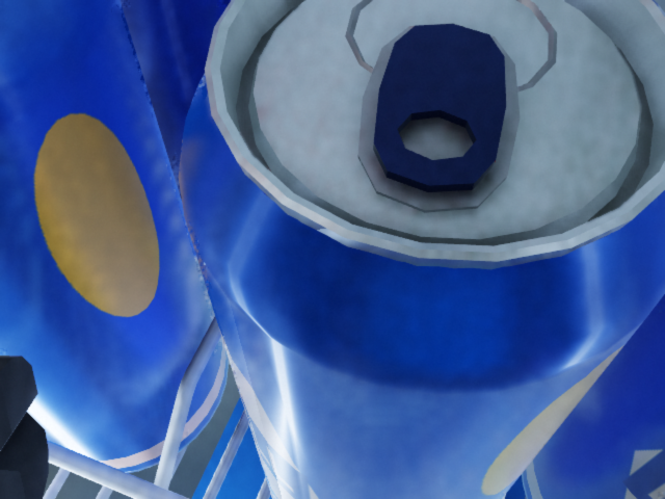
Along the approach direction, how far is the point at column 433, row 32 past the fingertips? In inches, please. 1.0 in
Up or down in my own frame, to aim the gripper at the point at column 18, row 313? down
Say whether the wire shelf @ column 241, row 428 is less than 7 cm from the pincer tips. no
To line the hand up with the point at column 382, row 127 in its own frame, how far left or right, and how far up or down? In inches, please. right 0.1 in, up 1.1 in
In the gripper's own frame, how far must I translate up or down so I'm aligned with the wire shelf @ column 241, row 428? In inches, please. down 3.8 in
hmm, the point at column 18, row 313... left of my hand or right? left
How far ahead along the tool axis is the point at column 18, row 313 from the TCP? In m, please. 0.051 m
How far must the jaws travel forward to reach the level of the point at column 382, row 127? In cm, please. 1.2 cm
